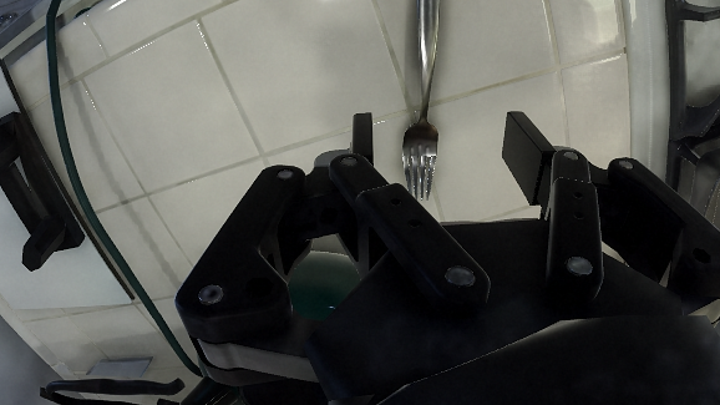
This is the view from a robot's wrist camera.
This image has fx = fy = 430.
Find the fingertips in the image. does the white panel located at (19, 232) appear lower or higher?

lower

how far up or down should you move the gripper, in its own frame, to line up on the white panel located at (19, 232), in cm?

down: 15.6

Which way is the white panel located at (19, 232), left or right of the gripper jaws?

left

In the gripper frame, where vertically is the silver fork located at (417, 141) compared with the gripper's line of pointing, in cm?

down: 6.2

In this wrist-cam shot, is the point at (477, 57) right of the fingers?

yes

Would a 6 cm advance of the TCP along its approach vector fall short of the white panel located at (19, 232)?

yes

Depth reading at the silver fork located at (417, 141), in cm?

29.9

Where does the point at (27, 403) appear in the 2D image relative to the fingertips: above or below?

below

